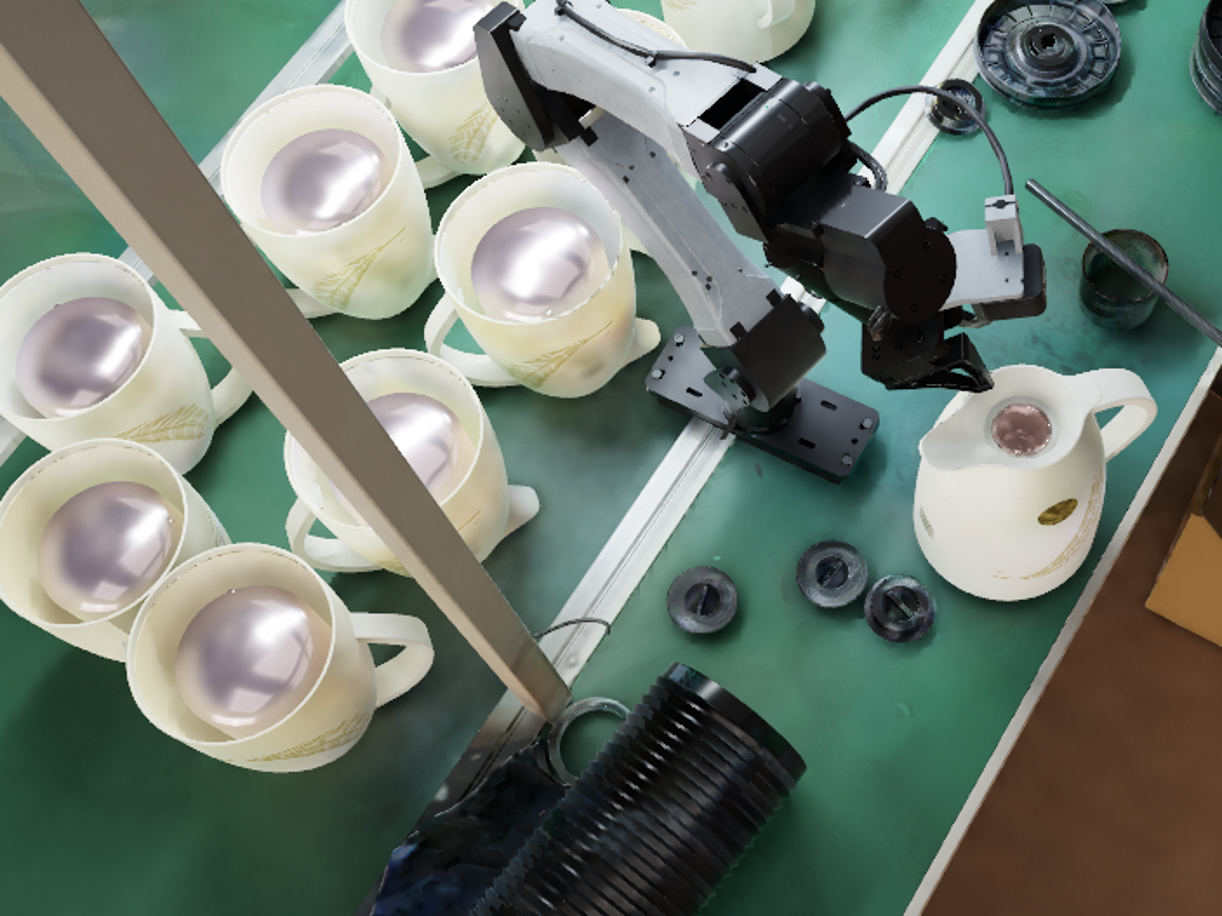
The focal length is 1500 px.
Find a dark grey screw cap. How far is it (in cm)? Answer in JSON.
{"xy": [833, 564], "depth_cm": 125.0}
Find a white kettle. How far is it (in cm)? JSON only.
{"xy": [972, 496], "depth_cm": 109.8}
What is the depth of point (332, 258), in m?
1.228
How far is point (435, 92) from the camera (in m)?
1.274
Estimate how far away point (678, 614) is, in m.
1.230
